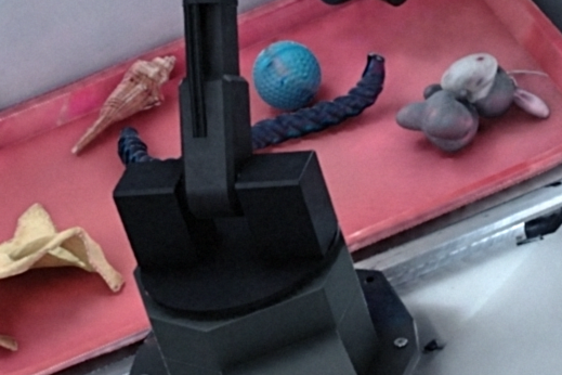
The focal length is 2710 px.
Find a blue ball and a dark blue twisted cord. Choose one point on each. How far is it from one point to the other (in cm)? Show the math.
Blue ball: at (296, 70), depth ≈ 161.4 cm
Dark blue twisted cord: at (305, 126), depth ≈ 159.7 cm
Gap across the image ≈ 3.3 cm
Depth gap = 161.4 - 159.7 = 1.7 cm
Distance = √(gap across the image² + depth gap²) = √(3.3² + 1.7²) = 3.7 cm
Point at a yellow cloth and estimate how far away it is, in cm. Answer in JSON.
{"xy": [27, 248], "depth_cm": 152.0}
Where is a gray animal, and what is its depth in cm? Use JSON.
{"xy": [451, 106], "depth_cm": 151.8}
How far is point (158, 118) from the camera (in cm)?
167.2
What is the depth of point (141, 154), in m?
1.61
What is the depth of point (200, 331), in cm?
130.4
